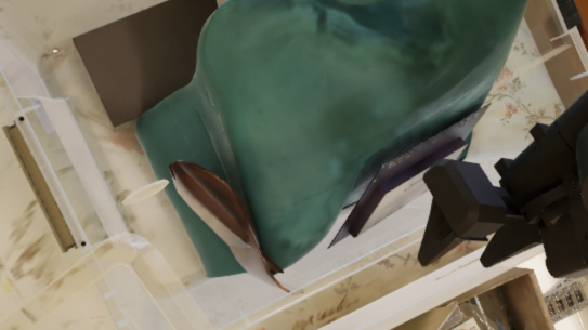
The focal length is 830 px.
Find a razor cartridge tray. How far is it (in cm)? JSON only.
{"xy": [560, 302], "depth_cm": 109.0}
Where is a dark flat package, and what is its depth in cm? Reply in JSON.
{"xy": [375, 205], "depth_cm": 85.3}
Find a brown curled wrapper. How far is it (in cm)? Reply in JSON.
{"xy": [231, 213], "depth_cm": 81.5}
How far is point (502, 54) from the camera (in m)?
0.832
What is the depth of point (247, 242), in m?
0.798
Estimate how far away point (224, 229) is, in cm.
81.7
